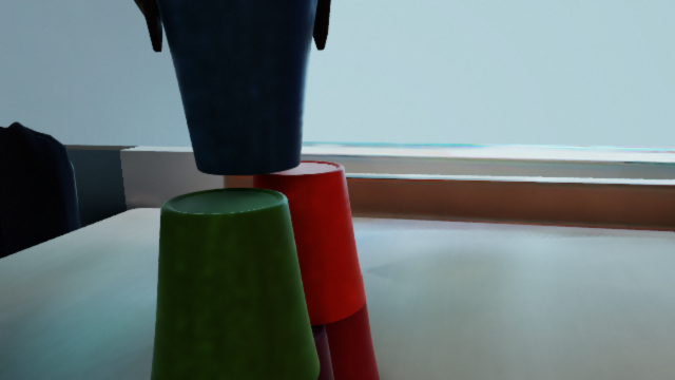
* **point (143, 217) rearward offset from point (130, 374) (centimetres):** 45.3
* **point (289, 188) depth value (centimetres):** 27.2
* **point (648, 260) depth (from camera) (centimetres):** 59.9
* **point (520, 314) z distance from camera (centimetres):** 47.0
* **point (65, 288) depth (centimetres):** 55.1
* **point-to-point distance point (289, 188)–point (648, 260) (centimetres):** 51.8
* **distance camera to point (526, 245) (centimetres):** 66.1
